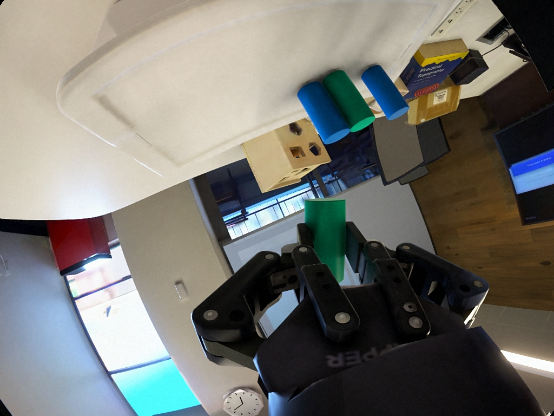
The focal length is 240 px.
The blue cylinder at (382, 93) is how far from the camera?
About 0.215m.
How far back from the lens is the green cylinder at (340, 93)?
About 0.203m.
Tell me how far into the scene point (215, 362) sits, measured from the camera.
About 0.082m.
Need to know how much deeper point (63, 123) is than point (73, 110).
About 0.112m.
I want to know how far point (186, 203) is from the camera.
About 1.650m.
